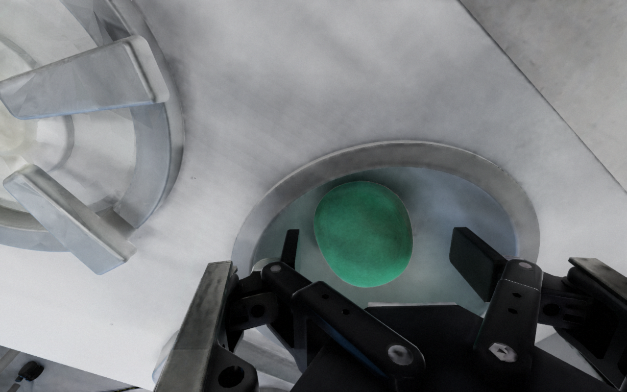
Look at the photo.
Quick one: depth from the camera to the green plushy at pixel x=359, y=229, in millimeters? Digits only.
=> 150
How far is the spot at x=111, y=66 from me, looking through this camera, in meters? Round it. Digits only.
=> 0.08
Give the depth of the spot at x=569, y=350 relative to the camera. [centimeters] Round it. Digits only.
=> 17
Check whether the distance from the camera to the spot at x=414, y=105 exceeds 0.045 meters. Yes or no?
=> Yes.
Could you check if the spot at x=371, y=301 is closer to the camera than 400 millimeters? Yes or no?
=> Yes.
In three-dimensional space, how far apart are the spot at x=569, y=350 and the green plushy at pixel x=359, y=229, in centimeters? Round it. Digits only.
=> 16
